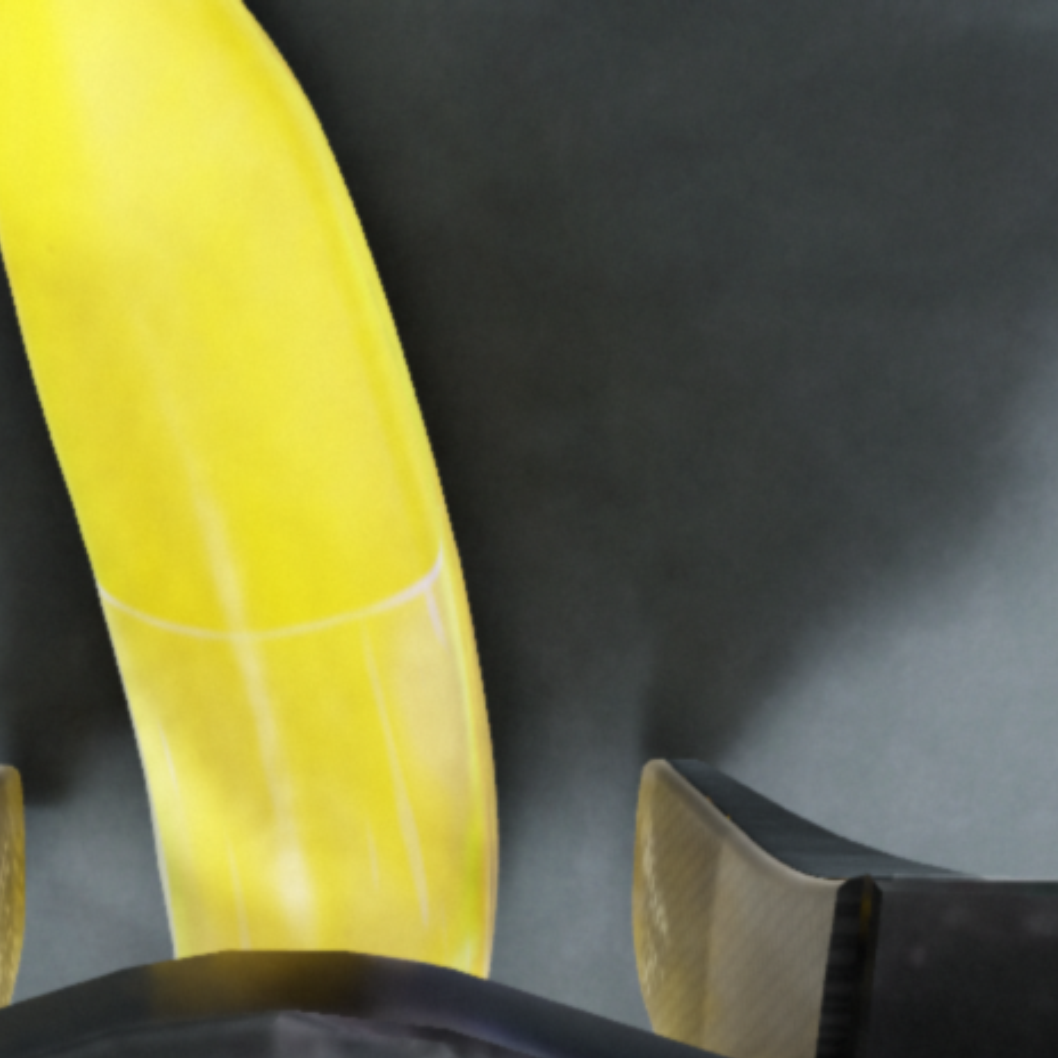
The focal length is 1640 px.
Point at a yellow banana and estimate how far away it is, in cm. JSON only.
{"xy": [306, 411], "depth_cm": 13.4}
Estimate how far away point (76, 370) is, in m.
0.133
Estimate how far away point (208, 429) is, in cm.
13.1
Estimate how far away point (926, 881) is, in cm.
10.4
